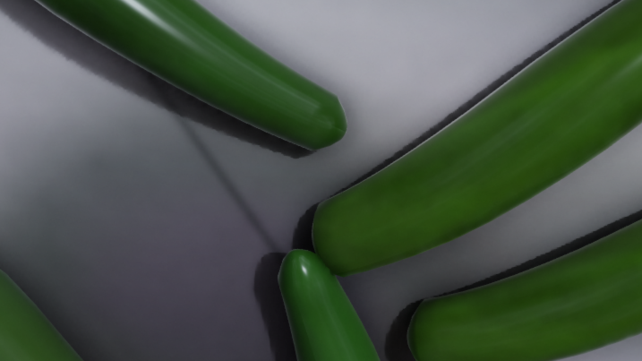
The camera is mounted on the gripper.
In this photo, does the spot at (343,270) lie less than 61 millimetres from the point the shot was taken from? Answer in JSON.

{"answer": false}

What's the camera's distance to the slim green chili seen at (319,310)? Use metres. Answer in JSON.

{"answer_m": 0.141}

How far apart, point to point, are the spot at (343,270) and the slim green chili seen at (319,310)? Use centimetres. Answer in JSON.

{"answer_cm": 1.0}

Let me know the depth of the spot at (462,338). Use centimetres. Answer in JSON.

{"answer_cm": 14.7}

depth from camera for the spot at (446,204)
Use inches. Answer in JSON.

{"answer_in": 5.0}

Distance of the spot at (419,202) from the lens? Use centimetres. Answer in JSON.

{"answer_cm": 12.8}

